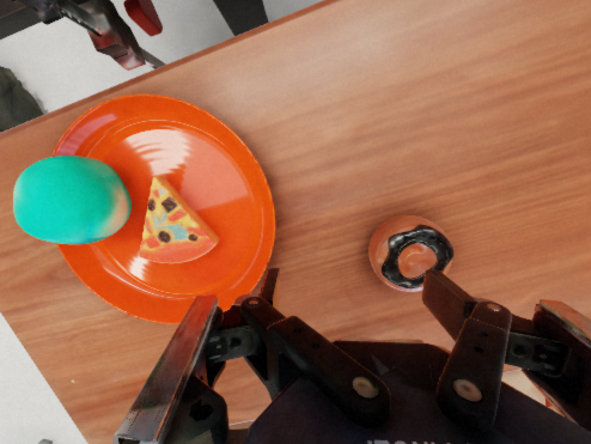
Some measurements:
Along the camera's viewing axis, the spot at <467, 29> is 0.18m out.
From the viewpoint of this photo, the green ball toy at <59, 193> is 0.16m away.
The distance from the camera to the doughnut toy at <410, 247> comes out to 0.19m.
From where the picture was taken, the pizza slice toy at <181, 236> is about 0.20m away.
The spot at <75, 356> has a depth from the camera of 0.26m.
